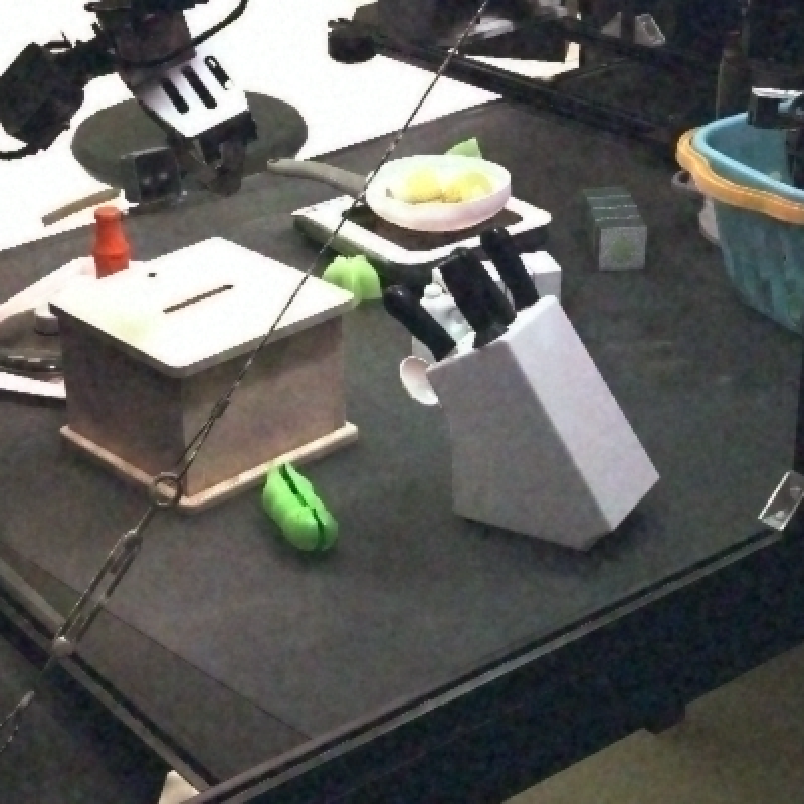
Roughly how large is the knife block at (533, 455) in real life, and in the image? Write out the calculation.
Real span ≈ 14.9 cm
Edge pixels: (465, 336), (588, 549)
Span in pixels = √((588 − 465)² + (549 − 336)²) = 246 px
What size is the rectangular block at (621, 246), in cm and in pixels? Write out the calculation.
Real span ≈ 4.1 cm
Edge pixels: (621, 219), (621, 271)
Span in pixels = 271 − 219 = 52 px
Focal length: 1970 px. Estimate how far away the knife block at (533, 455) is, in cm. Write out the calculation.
Distance from the camera = focal length × real span ÷ span in pixels = 1970 × 14.9 ÷ 246 = 119.3 cm
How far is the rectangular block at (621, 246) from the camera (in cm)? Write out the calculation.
Distance from the camera = focal length × real span ÷ span in pixels = 1970 × 4.1 ÷ 52 = 155.3 cm
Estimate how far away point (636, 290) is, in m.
1.534
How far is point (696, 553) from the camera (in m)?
1.193
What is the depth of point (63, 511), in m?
1.291
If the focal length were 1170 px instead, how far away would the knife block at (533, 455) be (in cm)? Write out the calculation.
Distance from the camera = focal length × real span ÷ span in pixels = 1170 × 14.9 ÷ 246 = 70.9 cm
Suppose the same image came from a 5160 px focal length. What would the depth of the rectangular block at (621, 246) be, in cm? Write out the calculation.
Distance from the camera = focal length × real span ÷ span in pixels = 5160 × 4.1 ÷ 52 = 406.8 cm
